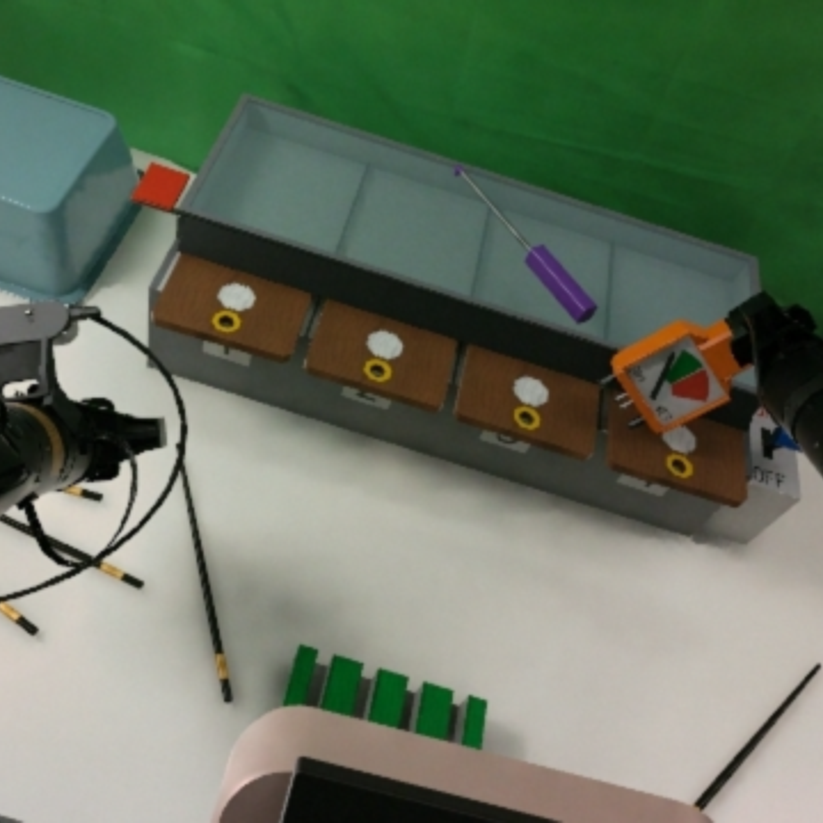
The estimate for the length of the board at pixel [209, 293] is 4.7 inches.
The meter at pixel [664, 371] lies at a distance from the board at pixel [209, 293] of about 14.8 inches.
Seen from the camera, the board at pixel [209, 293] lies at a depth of 29.1 inches.
